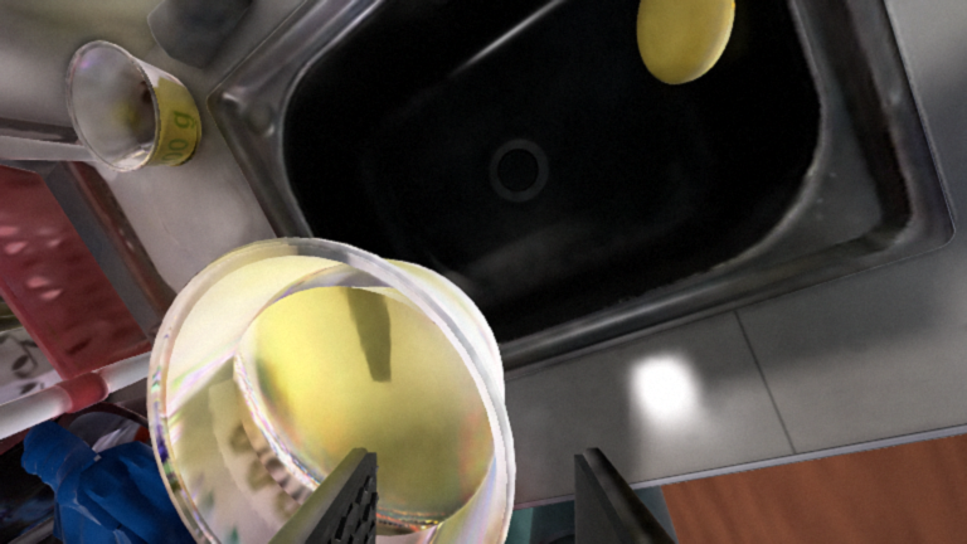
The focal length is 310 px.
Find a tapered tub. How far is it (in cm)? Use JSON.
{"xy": [156, 112], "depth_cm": 28.0}
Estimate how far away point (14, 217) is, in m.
0.30
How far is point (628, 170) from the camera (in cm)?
35.6
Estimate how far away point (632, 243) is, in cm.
36.3
